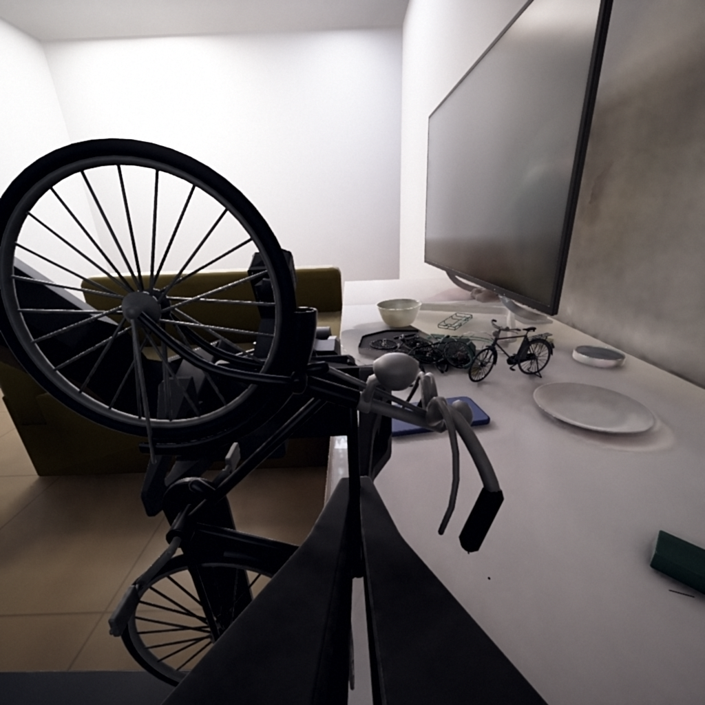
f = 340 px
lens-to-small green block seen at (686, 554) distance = 10.6 inches.
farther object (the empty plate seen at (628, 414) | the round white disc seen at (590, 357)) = The round white disc.
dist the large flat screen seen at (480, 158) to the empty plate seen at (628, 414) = 28.6 inches.
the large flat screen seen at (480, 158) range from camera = 34.9 inches.
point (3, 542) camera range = 47.2 inches.
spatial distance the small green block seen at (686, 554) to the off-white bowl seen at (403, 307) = 31.2 inches.
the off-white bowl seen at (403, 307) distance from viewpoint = 39.2 inches.
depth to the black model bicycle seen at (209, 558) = 3.9 inches.
